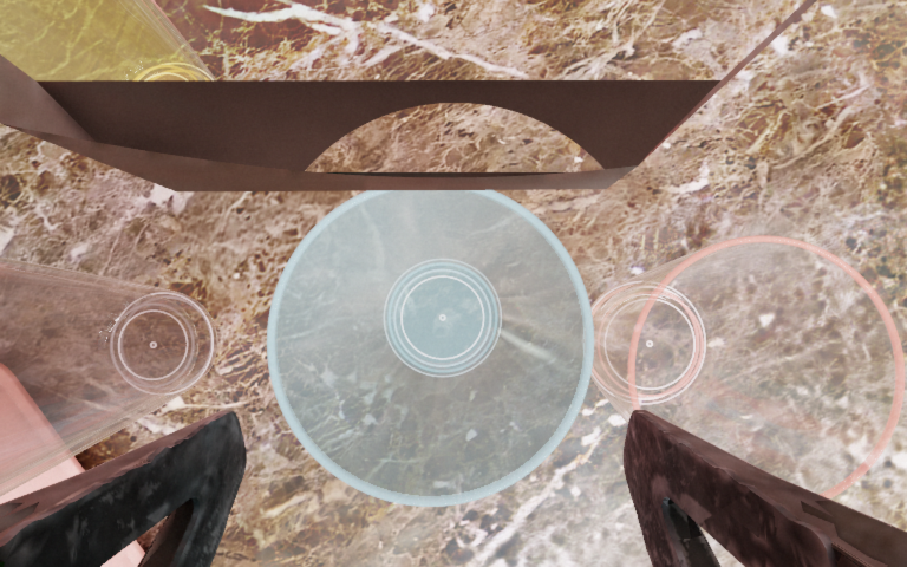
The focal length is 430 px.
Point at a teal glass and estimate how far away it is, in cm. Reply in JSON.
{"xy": [383, 293], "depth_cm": 19.4}
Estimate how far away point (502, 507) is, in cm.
21.5
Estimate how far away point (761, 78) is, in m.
0.221
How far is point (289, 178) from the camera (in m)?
0.018
